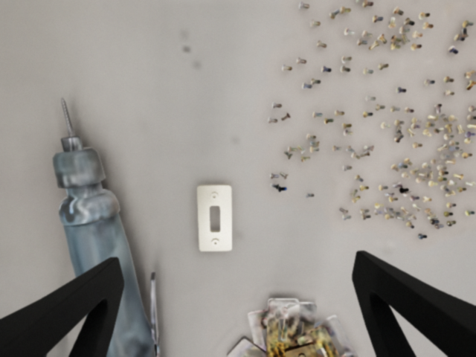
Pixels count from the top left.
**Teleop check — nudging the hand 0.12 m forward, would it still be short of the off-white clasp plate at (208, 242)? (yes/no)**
no

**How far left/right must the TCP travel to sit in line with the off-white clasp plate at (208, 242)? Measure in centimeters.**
Around 1.9 cm left.

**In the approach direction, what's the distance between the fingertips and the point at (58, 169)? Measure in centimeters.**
Approximately 6.6 cm.

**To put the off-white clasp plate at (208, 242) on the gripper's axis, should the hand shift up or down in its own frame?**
It's down.

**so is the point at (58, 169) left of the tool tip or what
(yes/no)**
yes

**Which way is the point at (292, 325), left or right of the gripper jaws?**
Right, judging by the image.

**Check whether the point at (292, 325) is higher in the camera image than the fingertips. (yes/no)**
No.

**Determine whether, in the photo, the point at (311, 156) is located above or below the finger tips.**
In the photo, the point at (311, 156) is above the finger tips.

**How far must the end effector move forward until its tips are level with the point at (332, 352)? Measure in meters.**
About 0.050 m.

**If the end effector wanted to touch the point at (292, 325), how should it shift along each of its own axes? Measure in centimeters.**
Move 4.1 cm right, 11.2 cm down and 6.0 cm forward.

